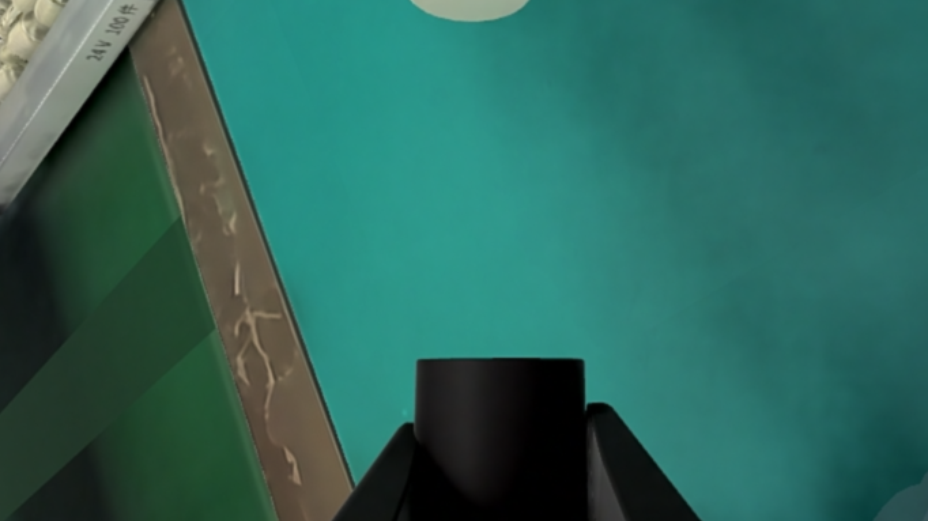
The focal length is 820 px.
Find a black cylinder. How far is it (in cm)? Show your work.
Position in the image: (519, 491)
Edge pixels: (419, 461), (586, 459)
Span in pixels = √((586 − 419)² + (461 − 459)²) = 167 px
True span ≈ 2.0 cm
Distance from the camera = focal length × true span / span in pixels = 820 × 2.0 / 167 = 9.8 cm
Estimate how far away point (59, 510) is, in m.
0.438
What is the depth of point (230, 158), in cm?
34.2
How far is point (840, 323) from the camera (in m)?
0.189
